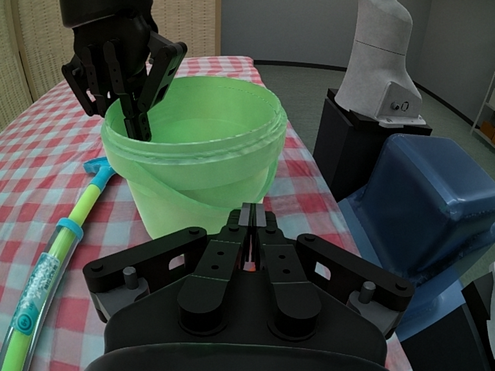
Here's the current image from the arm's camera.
Q: What translation, sideways and vertical only, points the jaws at the spot at x=419, y=252? Reply in plain English.
A: To point right at the spot at x=419, y=252, I need to shift 25.3 cm right and 11.7 cm down.
Q: What translation, sideways and vertical only, points the jaws at the spot at x=391, y=76? Reply in plain English.
A: To point right at the spot at x=391, y=76, I need to shift 25.6 cm right and 15.5 cm up.
Q: What translation, sideways and vertical only, points the jaws at the spot at x=139, y=116? Reply in plain English.
A: To point right at the spot at x=139, y=116, I need to shift 9.7 cm left and 6.8 cm up.
Q: How far must the end effector move forward until its tips are level with the spot at x=419, y=252? Reply in plain English.
A: The forward offset of the spot at x=419, y=252 from the gripper's fingertips along the approach axis is 12.7 cm.
Q: If the end effector travels 58 cm straight along where it's pointed, does it stop short of the spot at x=391, y=76?
A: No
Q: Please estimate how far the spot at x=139, y=116 lies ahead of the gripper tips along its pointing axis. Reply in plain English.
A: In the pointing direction, the distance still to close between the jaws and the spot at x=139, y=116 is 5.4 cm.
